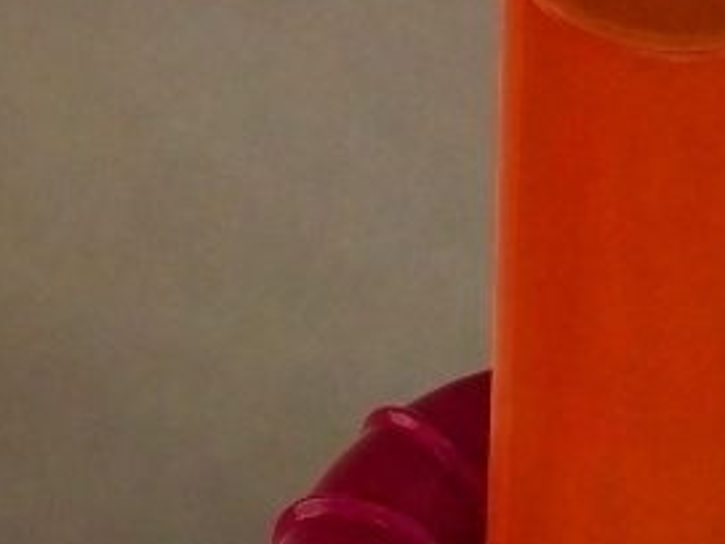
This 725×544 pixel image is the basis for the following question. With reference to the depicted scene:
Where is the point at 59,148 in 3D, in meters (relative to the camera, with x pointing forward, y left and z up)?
(0.882, 0.048, 0.020)

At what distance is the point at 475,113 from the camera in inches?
34.97

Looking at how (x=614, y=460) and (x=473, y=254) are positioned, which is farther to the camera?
(x=473, y=254)

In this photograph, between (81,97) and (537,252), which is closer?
(537,252)

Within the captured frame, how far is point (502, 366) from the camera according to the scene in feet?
2.23

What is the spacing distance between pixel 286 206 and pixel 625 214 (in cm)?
23.6

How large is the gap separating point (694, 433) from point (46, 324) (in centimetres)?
20.6

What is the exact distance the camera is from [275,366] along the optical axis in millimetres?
849

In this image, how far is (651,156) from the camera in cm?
63.3

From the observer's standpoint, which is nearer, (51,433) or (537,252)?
(537,252)

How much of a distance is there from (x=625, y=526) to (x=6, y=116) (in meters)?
0.23

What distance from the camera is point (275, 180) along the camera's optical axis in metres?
0.88

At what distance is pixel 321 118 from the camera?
88.7cm

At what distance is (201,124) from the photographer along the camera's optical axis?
0.89 m

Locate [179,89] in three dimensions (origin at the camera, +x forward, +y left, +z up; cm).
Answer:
(89.1, 2.9, 2.9)

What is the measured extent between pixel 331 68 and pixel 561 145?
259 millimetres

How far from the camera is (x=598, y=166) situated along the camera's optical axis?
63.7 cm
